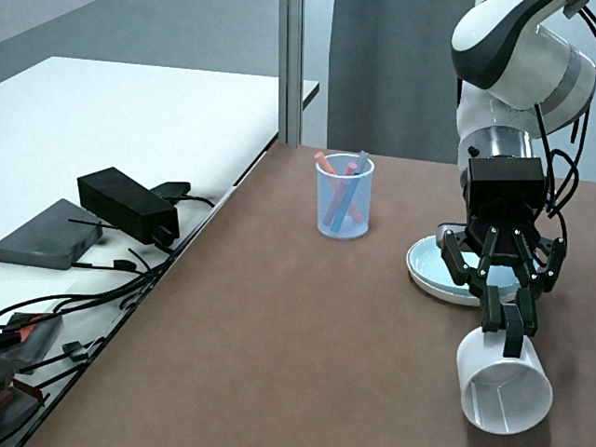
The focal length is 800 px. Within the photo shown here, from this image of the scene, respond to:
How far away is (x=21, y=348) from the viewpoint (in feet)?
3.203

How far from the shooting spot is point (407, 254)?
46.65 inches

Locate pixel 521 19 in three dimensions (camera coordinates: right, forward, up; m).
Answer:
(0.239, 0.849, 0.218)

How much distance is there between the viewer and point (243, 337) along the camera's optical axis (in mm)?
1040

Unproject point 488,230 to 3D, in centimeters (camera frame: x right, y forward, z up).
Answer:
(21.0, 88.0, -0.8)

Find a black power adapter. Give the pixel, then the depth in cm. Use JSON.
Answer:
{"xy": [100, 189], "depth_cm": 130.0}

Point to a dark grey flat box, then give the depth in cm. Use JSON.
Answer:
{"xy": [19, 247], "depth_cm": 118.8}

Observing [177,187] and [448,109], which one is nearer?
[177,187]

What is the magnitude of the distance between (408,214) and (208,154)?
1.449 feet

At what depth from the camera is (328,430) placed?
0.888 metres

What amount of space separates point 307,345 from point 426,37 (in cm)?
155.6

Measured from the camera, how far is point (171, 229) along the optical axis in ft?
4.112

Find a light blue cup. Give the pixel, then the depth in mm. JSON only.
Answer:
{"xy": [333, 221], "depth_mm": 1260}

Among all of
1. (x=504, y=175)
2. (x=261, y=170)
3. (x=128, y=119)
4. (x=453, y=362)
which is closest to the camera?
(x=504, y=175)

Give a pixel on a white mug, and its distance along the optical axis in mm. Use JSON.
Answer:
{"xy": [494, 384], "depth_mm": 899}

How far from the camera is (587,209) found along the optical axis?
1.370 m

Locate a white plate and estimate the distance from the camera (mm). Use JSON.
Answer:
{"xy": [465, 300], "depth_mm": 1092}

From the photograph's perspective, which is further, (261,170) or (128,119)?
(128,119)

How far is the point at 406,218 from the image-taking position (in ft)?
4.390

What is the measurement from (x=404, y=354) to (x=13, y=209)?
0.731 m

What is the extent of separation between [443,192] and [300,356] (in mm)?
543

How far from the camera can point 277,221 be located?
1.326 meters
